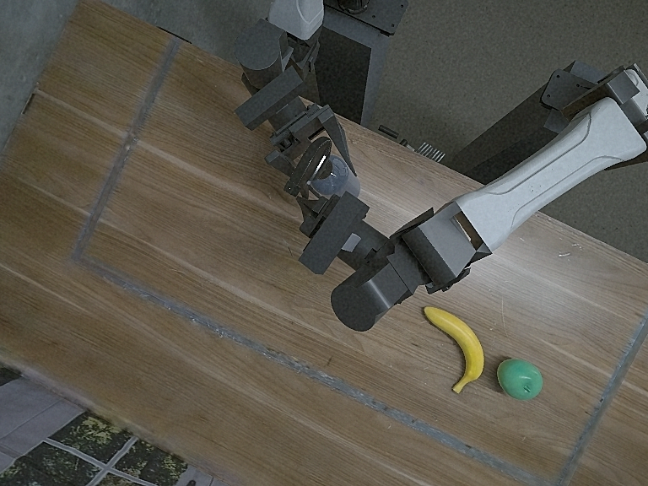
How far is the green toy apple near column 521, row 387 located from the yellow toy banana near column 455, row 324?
Approximately 14.9 cm.
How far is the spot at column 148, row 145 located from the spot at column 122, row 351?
Approximately 41.0 cm.
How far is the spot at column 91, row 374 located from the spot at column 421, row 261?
Approximately 72.5 cm.
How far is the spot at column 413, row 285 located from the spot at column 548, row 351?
Approximately 50.2 cm.
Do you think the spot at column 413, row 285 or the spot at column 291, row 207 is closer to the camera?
The spot at column 413, row 285, by the look of it.
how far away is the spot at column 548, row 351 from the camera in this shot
Roughly 80.4 cm from the viewpoint.
